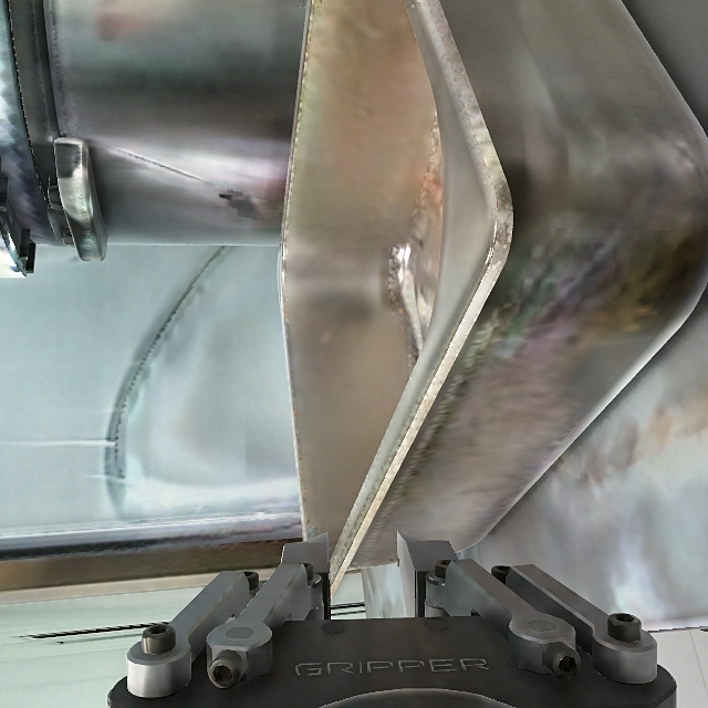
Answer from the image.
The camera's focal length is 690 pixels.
what correction lines the end effector up with the spot at (410, 321)? horizontal and vertical
Use m. Roughly is fine. Reply in plain English.
Translate 0.05 m right and 0.07 m up.
Relative to where the hand is now, is the spot at (59, 111) left or right? Reply in plain English.
From what I can see, left.
The spot at (188, 201), left of the hand or right of it? Reply in plain English.
Hmm, left.
Robot, how far forward along the gripper's axis is the spot at (59, 111) from your fingertips? Use m. Roughly is fine. Reply in plain English.
0.28 m.
How far forward of the tool tip is the spot at (188, 201), along the tool axis? Use m. Roughly is fine. Reply in plain English.
Estimated 0.36 m.
